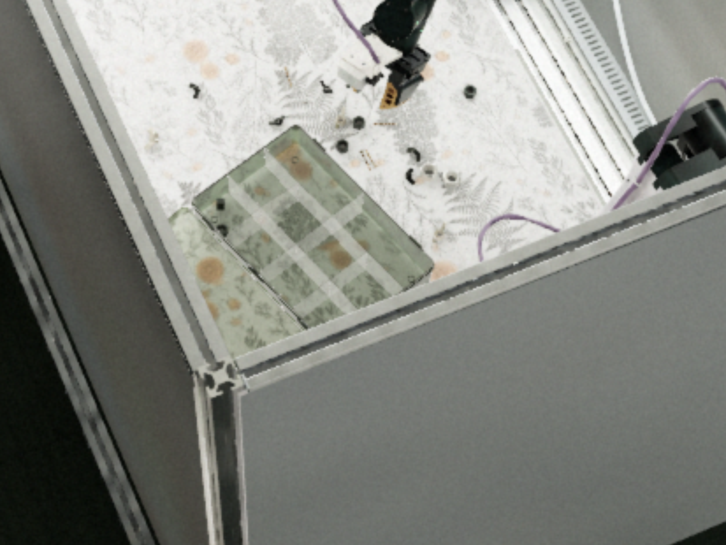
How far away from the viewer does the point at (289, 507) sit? 2.10m
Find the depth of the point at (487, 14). 3.13m
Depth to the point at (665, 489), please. 2.61m
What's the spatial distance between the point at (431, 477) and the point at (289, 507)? 0.18m
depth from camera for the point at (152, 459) 2.45m
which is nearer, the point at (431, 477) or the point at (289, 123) The point at (431, 477)
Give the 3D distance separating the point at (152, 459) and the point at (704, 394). 0.63m
